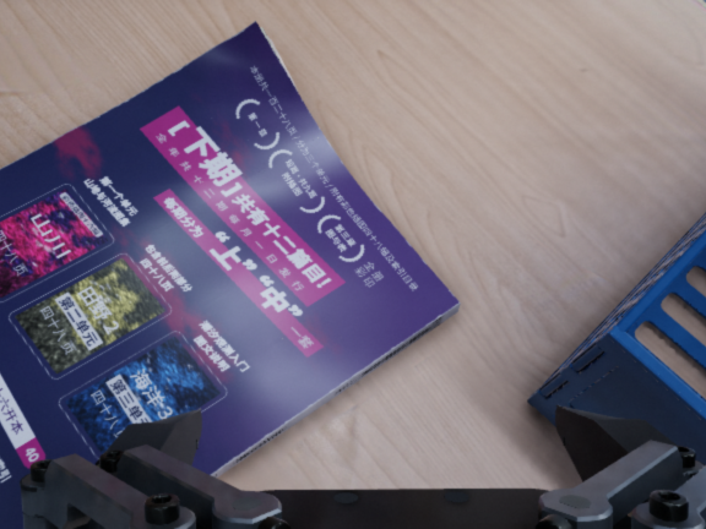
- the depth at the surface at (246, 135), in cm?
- 38.8 cm
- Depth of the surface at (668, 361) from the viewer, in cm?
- 38.3 cm
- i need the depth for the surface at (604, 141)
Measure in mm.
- 444 mm
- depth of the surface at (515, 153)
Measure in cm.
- 43.0 cm
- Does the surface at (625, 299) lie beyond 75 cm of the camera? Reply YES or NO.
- NO
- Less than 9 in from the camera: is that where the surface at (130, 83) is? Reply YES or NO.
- NO
